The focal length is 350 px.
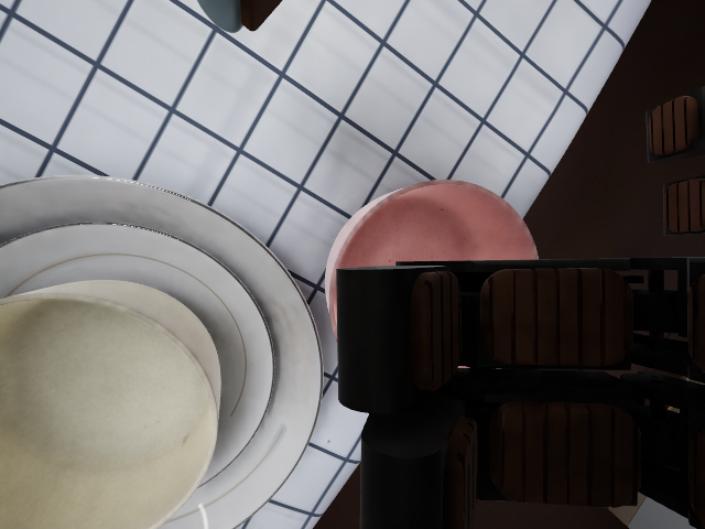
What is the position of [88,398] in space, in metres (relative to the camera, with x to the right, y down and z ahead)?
(-0.135, 0.068, 0.178)

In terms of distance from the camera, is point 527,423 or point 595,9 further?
point 595,9

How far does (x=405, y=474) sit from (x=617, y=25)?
0.977 feet

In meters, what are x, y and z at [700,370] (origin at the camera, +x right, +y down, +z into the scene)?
(0.058, 0.018, 0.058)

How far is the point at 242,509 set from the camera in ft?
0.628

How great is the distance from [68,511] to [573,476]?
0.201 metres

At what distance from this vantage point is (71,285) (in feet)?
0.451

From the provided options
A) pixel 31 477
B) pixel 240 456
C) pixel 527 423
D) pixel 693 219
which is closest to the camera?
pixel 527 423

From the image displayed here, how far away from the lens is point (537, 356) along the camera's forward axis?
6.4cm

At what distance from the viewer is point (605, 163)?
107.2 cm

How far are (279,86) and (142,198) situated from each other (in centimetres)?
9.1

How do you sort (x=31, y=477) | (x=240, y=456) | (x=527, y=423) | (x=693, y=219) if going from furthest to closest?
(x=240, y=456)
(x=31, y=477)
(x=693, y=219)
(x=527, y=423)

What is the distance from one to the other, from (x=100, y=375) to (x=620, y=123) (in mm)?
1379

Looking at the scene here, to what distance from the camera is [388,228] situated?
0.211m

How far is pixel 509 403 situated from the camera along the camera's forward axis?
0.064 m

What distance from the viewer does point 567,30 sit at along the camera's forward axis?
0.707ft

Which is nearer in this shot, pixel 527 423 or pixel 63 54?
pixel 527 423

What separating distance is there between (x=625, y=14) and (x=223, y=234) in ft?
0.918

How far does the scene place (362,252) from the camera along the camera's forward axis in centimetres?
21.0

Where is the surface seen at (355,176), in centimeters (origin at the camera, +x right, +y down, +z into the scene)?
(0.2, -5.1, 20.4)

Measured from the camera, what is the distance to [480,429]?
66 millimetres

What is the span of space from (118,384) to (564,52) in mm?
321

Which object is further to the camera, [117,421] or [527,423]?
[117,421]
